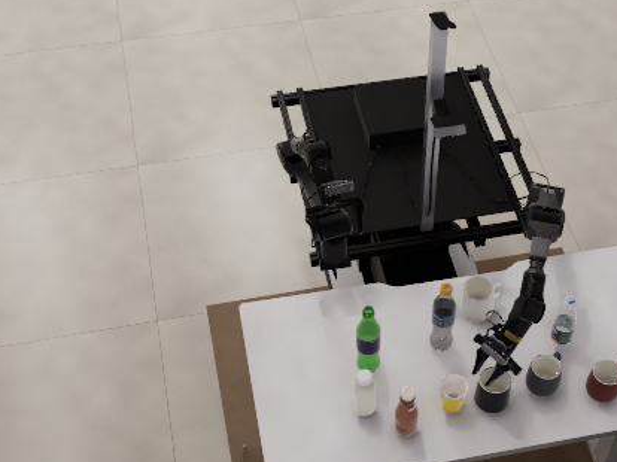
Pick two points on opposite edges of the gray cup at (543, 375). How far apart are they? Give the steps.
Physical span ≈ 11.3 cm
Opposite edges: (543, 353), (543, 396)
Span in the image = 396 − 353 = 43 px
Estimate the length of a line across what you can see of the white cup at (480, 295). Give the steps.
Physical span ≈ 11.9 cm
Opposite edges: (472, 320), (487, 279)
Span in the image = √((487 − 472)² + (320 − 279)²) = 44 px
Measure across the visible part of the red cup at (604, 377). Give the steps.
Physical span ≈ 11.3 cm
Opposite edges: (601, 402), (607, 359)
Span in the image = √((607 − 601)² + (402 − 359)²) = 43 px
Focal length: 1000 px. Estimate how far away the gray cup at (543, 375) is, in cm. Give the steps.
Distance from the camera = focal length × physical span / span in the image = 1000 × 11.3 / 43 = 262.8 cm
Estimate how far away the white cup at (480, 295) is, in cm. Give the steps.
Distance from the camera = focal length × physical span / span in the image = 1000 × 11.9 / 44 = 270.5 cm
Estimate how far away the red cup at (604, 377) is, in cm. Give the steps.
Distance from the camera = focal length × physical span / span in the image = 1000 × 11.3 / 43 = 262.8 cm
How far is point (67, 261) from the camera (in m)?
3.699
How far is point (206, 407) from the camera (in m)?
3.361
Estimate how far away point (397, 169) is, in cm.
306.1
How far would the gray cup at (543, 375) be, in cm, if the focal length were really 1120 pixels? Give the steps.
Distance from the camera = focal length × physical span / span in the image = 1120 × 11.3 / 43 = 294.3 cm
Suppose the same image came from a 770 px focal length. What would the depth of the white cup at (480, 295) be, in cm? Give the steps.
Distance from the camera = focal length × physical span / span in the image = 770 × 11.9 / 44 = 208.2 cm
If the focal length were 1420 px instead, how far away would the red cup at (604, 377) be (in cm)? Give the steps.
Distance from the camera = focal length × physical span / span in the image = 1420 × 11.3 / 43 = 373.2 cm
